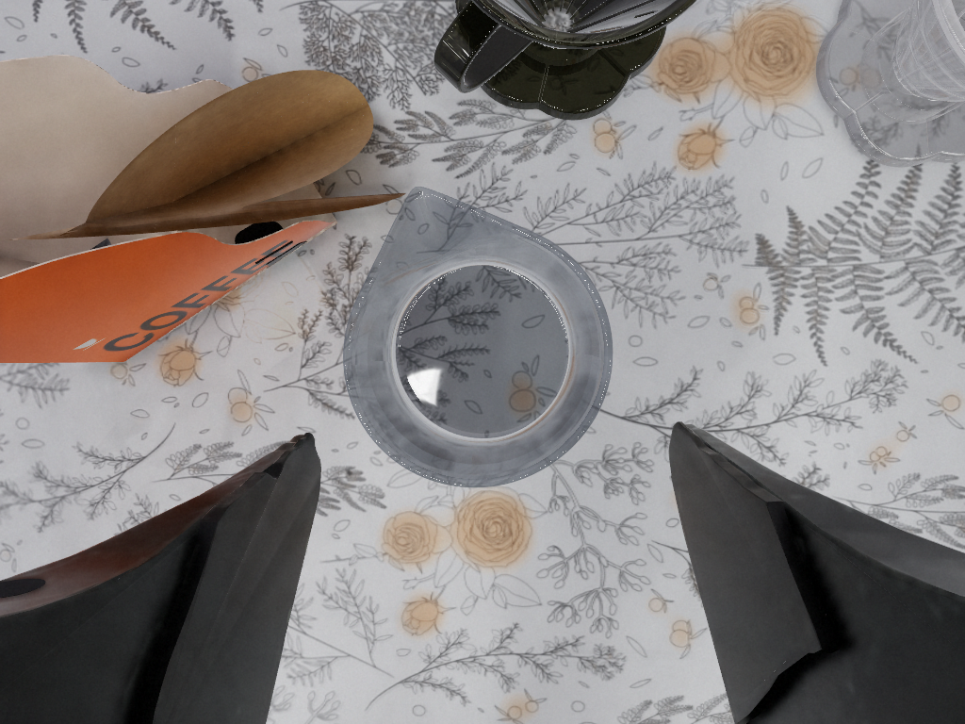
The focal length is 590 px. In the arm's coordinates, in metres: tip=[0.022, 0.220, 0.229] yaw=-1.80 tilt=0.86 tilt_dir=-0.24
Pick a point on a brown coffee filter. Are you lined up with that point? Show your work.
Brown coffee filter: at (256, 216)
Spot straight below the gripper: (491, 380)
Gap right in the picture: about -0.088 m
Gap up in the picture: about 0.068 m
Picture right, in the arm's axes = (cos(yaw), sin(yaw)) = (cos(-1.80), sin(-1.80)) = (-0.227, -0.974)
Picture up, in the arm's axes = (-sin(yaw), cos(yaw)) = (0.974, -0.227)
Move = gap right * picture right + gap up * picture up = -0.088 * (-0.227, -0.974) + 0.068 * (0.974, -0.227) = (0.086, 0.070) m
Target = tip + move = (0.022, 0.220) + (0.086, 0.070) = (0.108, 0.290) m
Length of the move = sqrt(0.086^2 + 0.070^2) = 0.111 m
Lined up (within 0.02 m)? 0.111 >= 0.02, so no
